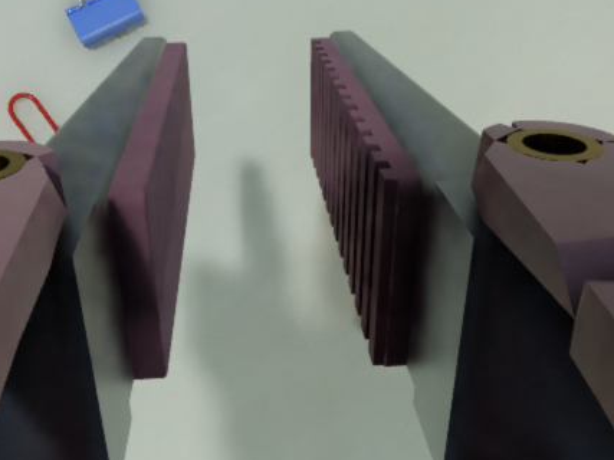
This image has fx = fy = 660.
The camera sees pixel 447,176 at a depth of 5 centimeters.
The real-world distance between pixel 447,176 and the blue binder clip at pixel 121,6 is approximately 16 centimeters.
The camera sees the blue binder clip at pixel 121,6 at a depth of 18 centimeters.
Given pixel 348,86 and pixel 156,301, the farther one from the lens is pixel 348,86.
